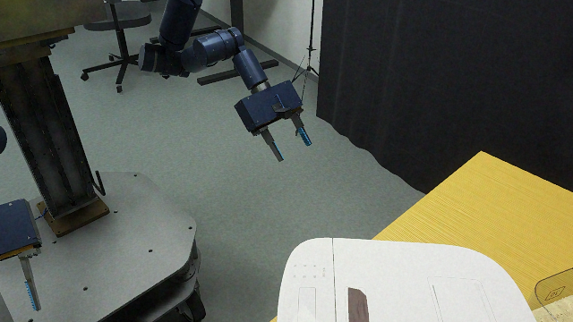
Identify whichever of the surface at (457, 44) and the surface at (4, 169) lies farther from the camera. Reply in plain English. In terms of distance to the camera, between the surface at (457, 44) and the surface at (4, 169) the larger belongs to the surface at (4, 169).
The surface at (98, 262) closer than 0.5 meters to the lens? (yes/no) no
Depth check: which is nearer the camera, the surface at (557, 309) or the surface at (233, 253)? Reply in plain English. Between the surface at (557, 309) and the surface at (233, 253), the one that comes first in depth is the surface at (557, 309).
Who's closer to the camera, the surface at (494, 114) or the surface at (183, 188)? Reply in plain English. When the surface at (494, 114) and the surface at (183, 188) are compared by distance to the camera, the closer is the surface at (494, 114).
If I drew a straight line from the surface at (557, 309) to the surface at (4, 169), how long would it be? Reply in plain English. The straight-line distance between the surface at (557, 309) and the surface at (4, 169) is 2.46 meters.
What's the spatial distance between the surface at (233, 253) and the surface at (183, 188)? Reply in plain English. The surface at (233, 253) and the surface at (183, 188) are 0.52 meters apart.
